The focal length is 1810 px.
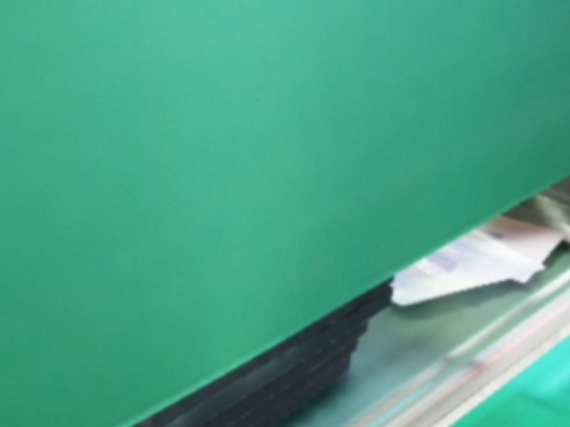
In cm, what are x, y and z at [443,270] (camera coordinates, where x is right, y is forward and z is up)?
(18.6, 212.7, -6.8)

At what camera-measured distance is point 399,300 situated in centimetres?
205.7

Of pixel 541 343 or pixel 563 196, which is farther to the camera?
pixel 563 196

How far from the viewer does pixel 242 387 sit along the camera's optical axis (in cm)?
172.8

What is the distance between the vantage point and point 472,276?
6.947 ft

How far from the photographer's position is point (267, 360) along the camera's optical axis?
175.3cm

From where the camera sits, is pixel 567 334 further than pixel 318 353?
Yes

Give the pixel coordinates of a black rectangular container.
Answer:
(327,333)

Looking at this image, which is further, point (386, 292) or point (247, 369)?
point (386, 292)

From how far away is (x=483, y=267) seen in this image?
2.144 metres

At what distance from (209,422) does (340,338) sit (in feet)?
0.729

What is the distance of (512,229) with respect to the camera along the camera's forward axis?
7.391 ft

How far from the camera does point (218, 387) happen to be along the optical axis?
5.555 feet

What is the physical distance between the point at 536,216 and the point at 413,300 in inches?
10.91

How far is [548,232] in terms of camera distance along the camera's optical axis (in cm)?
224.1

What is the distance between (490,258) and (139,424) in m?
0.675

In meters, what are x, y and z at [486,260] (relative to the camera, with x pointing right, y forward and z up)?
(0.241, 2.163, -0.056)

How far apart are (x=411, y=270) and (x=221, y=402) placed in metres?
0.477
